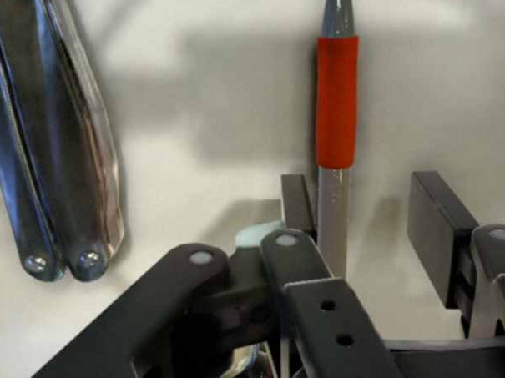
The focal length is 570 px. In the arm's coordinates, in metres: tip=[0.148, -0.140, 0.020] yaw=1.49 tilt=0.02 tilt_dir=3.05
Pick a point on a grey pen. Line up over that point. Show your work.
Grey pen: at (336, 54)
Spot straight below the gripper: (347, 183)
Gap right in the picture ≈ -0.006 m
Gap up in the picture ≈ 0.044 m
Picture right, in the arm's axes = (cos(yaw), sin(yaw)) = (cos(1.49), sin(1.49)) = (0.081, 0.997)
Picture up, in the arm's axes = (-sin(yaw), cos(yaw)) = (-0.997, 0.081)
Move = gap right × picture right + gap up × picture up = -0.006 × (0.081, 0.997) + 0.044 × (-0.997, 0.081) = (-0.044, -0.002) m
Goal = tip + move = (0.148, -0.140) + (-0.044, -0.002) = (0.104, -0.142) m
Distance to move = √((-0.044)² + (-0.002)²) = 0.044 m
Lined up before the move (within 0.02 m)? 0.044 ≥ 0.02, so no
